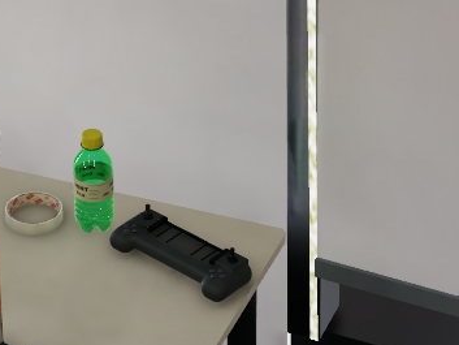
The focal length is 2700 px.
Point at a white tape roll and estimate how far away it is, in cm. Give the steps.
Position in the image: (40, 199)
Edge pixels: (5, 212), (62, 212)
Apparent span = 62 - 5 = 57 px
True span ≈ 8.4 cm
Depth = focal length × true span / apparent span = 2700 × 8.4 / 57 = 397.9 cm
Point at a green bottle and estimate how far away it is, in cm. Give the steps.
Position in the image: (100, 172)
Edge pixels: (73, 187), (114, 187)
Apparent span = 114 - 73 = 41 px
True span ≈ 6.0 cm
Depth = focal length × true span / apparent span = 2700 × 6.0 / 41 = 395.1 cm
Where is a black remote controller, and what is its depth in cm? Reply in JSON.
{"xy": [206, 267], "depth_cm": 382.3}
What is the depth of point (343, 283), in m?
4.257
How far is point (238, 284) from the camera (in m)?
3.813
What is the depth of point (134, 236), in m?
3.890
